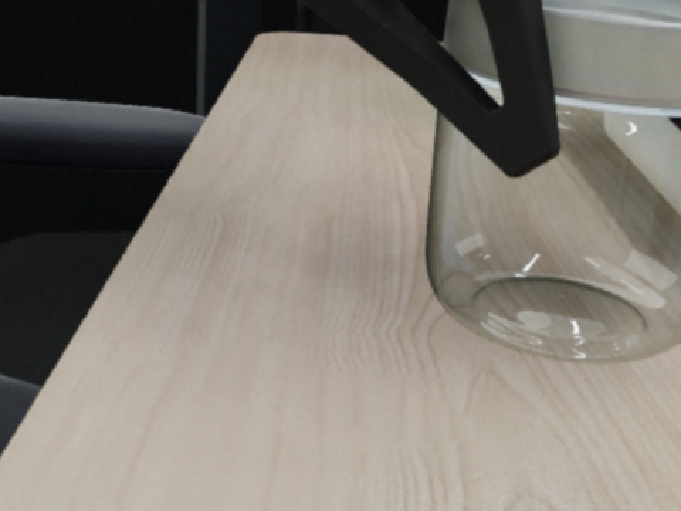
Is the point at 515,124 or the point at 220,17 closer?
the point at 515,124

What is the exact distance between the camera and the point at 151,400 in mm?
254

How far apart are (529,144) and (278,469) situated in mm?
89

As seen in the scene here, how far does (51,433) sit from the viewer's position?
0.24 meters

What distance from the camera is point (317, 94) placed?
57.7 centimetres

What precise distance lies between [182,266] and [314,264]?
3.9cm

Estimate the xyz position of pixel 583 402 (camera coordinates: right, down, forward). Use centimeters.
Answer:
(5.7, 3.5, 26.5)

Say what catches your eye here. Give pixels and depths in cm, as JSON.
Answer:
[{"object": "grey lid", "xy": [609, 46], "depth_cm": 24.2}]

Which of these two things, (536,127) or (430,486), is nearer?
(430,486)

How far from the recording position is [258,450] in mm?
236

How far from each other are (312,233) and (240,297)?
61 millimetres

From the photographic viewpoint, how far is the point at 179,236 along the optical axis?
0.36 metres

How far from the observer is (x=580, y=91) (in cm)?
24.6

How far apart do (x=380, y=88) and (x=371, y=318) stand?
314 mm

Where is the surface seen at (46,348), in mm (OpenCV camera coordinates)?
(-277, 88, 1077)

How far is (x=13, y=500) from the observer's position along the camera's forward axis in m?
0.21

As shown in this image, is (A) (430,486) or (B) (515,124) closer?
(A) (430,486)

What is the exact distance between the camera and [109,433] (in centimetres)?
23.9
